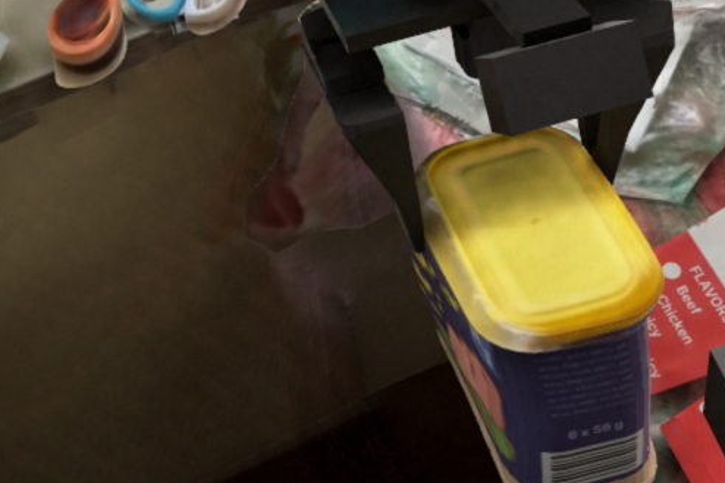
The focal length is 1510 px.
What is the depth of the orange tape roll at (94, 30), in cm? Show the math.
Physical size ≈ 3.9 cm
Opposite edges: (50, 41), (124, 30)
Size in pixels = √((124 - 50)² + (41 - 30)²) = 75 px
Depth = focal length · physical size / size in pixels = 1510 · 3.9 / 75 = 78.5 cm
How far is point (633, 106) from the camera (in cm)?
51.8
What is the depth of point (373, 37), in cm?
46.8
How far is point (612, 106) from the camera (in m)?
0.42
